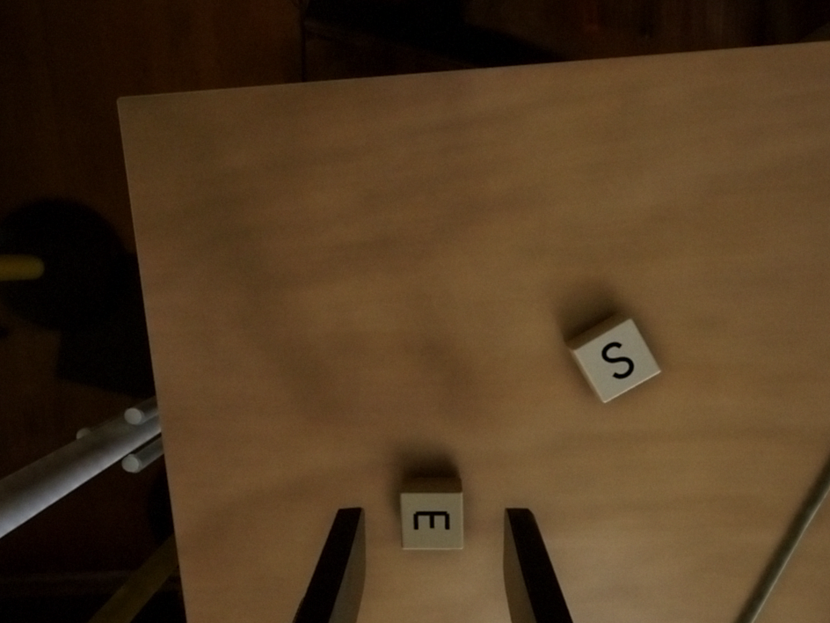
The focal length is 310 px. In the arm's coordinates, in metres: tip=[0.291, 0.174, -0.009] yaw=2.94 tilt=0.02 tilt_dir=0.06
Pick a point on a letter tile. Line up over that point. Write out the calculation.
Letter tile: at (430, 530)
Spot straight below the gripper: (434, 507)
Offset right in the image ≈ -0.002 m
Offset up in the image ≈ -0.007 m
Image right, in the arm's axes = (cos(yaw), sin(yaw)) = (cos(2.94), sin(2.94)) = (-0.980, 0.200)
Image up, in the arm's axes = (-sin(yaw), cos(yaw)) = (-0.200, -0.980)
Move = offset right · image right + offset up · image up = -0.002 · (-0.980, 0.200) + (-0.007) · (-0.200, -0.980) = (0.003, 0.006) m
New position = tip + move = (0.291, 0.174) + (0.003, 0.006) = (0.294, 0.180) m
Length of the move = √(0.003² + 0.006²) = 0.007 m
Lined up before the move (within 0.02 m)? 0.007 < 0.02, so yes
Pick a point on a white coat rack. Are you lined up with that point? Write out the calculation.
White coat rack: at (12, 499)
Spot straight below the gripper: (434, 507)
Offset right in the image ≈ -0.319 m
Offset up in the image ≈ -0.106 m (measured parallel to the ground, though from here the point appears above the landing spot)
Image right, in the arm's axes = (cos(yaw), sin(yaw)) = (cos(2.94), sin(2.94)) = (-0.980, 0.200)
Image up, in the arm's axes = (-sin(yaw), cos(yaw)) = (-0.200, -0.980)
Move = offset right · image right + offset up · image up = -0.319 · (-0.980, 0.200) + (-0.106) · (-0.200, -0.980) = (0.334, 0.040) m
New position = tip + move = (0.291, 0.174) + (0.334, 0.040) = (0.625, 0.214) m
Length of the move = √(0.334² + 0.040²) = 0.336 m
Lined up (within 0.02 m)? 0.336 ≥ 0.02, so no
